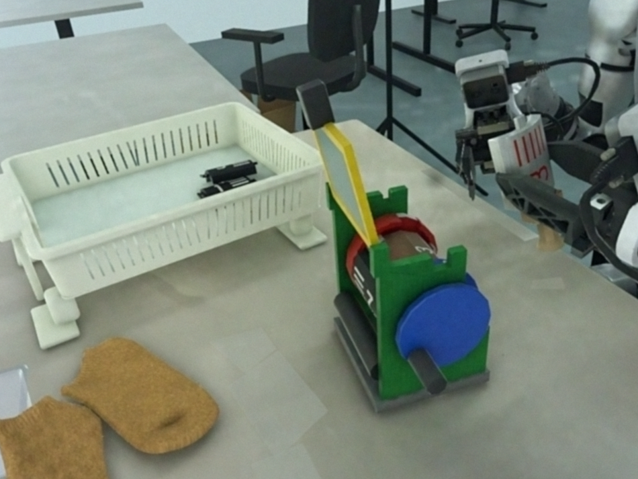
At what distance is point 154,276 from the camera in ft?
2.27

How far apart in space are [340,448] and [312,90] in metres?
0.28

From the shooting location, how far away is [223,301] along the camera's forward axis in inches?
25.20

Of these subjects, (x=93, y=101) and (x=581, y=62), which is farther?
(x=93, y=101)

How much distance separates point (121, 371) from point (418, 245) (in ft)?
0.96

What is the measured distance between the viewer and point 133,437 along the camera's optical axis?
472 millimetres

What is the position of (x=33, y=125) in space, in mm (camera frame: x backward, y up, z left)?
(-1363, 265, 666)

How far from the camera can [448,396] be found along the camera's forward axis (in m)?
0.50

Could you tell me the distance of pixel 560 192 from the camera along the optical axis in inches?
18.12

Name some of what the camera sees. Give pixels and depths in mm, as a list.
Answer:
- brown sock (69,441): 452 mm
- toy printing press (431,295): 429 mm
- white basket (60,226): 721 mm

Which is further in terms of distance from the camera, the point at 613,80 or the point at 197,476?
the point at 613,80

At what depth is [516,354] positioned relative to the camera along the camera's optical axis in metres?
0.54

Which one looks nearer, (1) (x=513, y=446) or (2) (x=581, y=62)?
(1) (x=513, y=446)

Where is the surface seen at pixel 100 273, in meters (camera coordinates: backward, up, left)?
(-0.599, -0.035, 0.224)

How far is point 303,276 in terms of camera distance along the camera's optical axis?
0.67 metres

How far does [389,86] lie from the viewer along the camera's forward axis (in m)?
2.21

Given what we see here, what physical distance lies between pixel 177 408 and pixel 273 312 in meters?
0.16

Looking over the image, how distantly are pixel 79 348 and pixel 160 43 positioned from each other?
5.362ft
